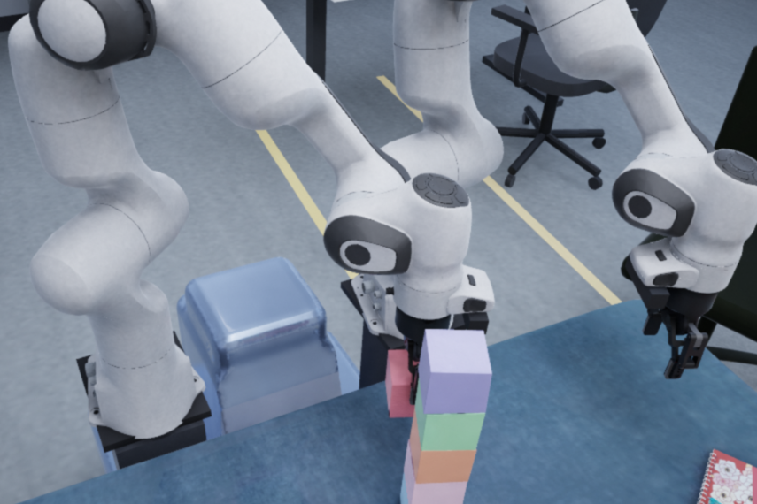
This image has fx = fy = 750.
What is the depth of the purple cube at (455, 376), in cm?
87.7
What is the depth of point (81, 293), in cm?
90.8
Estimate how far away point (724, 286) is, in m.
1.009
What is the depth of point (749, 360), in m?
2.260
